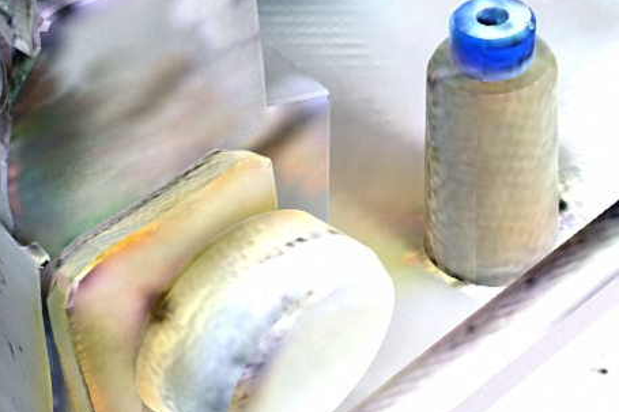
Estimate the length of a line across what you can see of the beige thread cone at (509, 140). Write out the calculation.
Actual span: about 5.3 cm
Edges: (424, 140), (557, 140)
Span in the image = 557 - 424 = 133 px
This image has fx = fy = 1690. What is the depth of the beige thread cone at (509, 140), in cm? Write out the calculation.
Depth = focal length * actual span / span in the image = 1690 * 5.3 / 133 = 67.3 cm
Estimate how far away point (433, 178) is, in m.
0.69
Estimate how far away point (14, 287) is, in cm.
57.4
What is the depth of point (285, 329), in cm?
56.3
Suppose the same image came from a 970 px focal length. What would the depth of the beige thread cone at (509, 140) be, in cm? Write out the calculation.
Depth = focal length * actual span / span in the image = 970 * 5.3 / 133 = 38.7 cm
